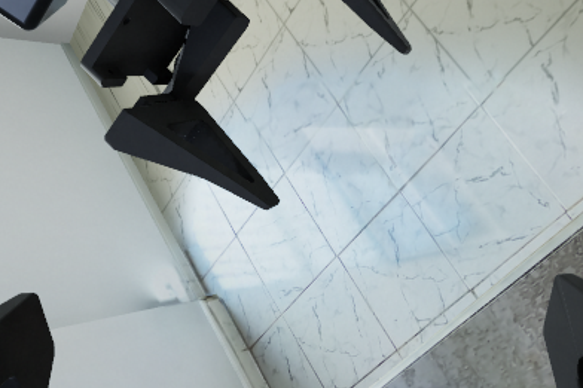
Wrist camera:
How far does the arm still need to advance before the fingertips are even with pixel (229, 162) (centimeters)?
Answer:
Approximately 19.6 centimeters
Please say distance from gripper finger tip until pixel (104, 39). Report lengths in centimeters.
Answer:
Approximately 20.9 centimeters
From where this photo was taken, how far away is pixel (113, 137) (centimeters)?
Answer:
Approximately 29.3 centimeters
